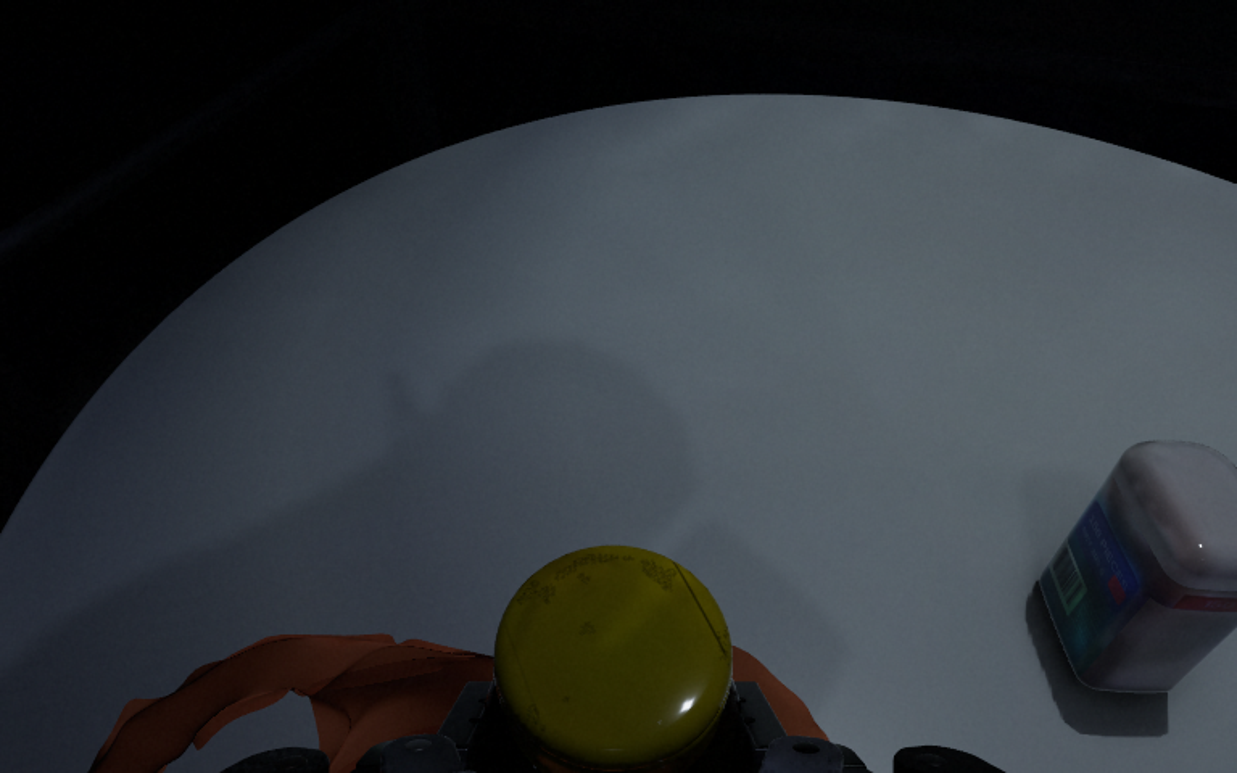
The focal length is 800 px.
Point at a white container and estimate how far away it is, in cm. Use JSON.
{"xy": [1139, 630], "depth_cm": 29.9}
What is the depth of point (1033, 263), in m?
0.556
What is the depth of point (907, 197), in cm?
61.6
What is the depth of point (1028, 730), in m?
0.322
